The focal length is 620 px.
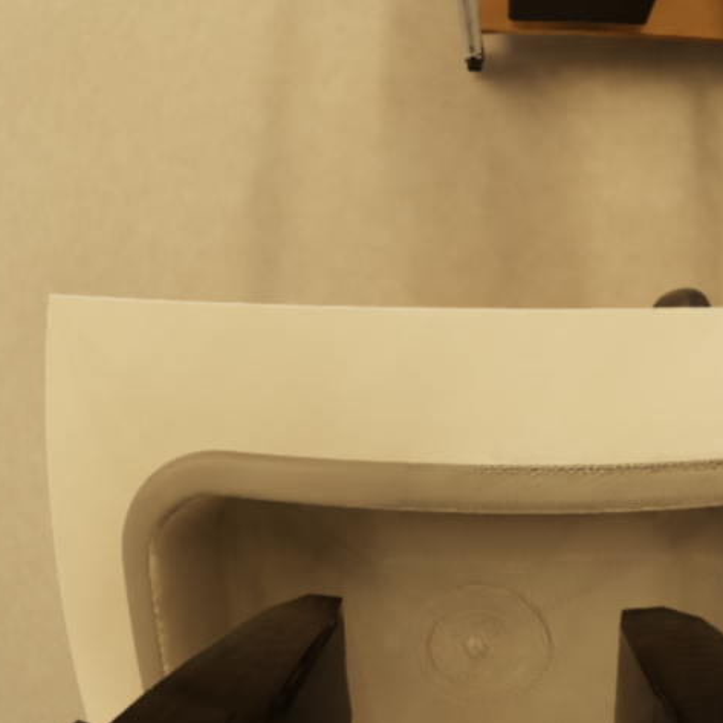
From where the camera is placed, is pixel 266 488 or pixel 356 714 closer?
pixel 266 488

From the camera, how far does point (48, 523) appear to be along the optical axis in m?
0.86

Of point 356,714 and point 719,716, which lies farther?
point 356,714

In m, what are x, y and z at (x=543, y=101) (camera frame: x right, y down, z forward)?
(0.212, -0.311, 0.677)

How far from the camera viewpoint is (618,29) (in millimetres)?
571

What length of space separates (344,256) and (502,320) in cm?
57.2

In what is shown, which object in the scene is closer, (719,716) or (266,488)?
(719,716)

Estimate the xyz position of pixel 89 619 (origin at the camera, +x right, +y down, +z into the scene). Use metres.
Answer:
(-0.110, 0.103, 0.220)

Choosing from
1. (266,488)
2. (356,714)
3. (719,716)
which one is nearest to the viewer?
(719,716)

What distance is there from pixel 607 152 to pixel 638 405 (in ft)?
1.94

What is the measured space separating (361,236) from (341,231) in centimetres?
2.6

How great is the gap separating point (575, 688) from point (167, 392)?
20.6 centimetres

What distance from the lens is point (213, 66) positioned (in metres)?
0.78

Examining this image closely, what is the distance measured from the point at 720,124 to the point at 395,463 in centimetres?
68.4

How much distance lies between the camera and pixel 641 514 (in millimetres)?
233

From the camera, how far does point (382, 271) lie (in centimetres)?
72.8

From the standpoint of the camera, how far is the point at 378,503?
0.612 ft

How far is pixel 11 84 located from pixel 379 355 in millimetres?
1012

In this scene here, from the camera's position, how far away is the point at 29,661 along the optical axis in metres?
0.89

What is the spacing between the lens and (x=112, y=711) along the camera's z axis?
221 millimetres

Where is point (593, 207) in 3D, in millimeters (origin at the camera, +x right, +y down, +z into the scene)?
(267, -177, 668)

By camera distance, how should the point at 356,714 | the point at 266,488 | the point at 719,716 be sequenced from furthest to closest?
the point at 356,714 → the point at 266,488 → the point at 719,716

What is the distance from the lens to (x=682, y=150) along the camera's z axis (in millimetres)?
639
